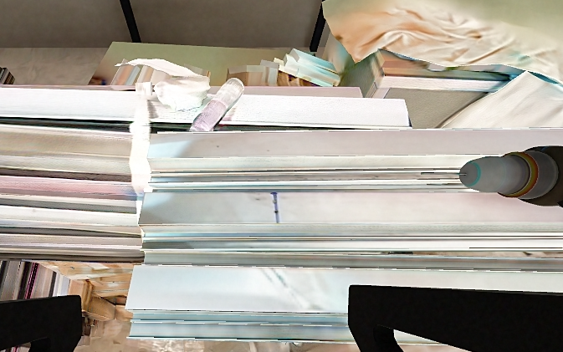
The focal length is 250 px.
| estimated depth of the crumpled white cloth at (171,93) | 45.9cm. |
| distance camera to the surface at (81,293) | 66.8cm. |
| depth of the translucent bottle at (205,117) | 43.4cm. |
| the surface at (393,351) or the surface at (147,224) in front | The surface at (393,351). |
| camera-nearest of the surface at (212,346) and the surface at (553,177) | The surface at (553,177). |
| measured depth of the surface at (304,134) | 33.5cm. |
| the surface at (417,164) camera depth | 36.0cm. |
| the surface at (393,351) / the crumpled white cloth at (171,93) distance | 50.1cm. |
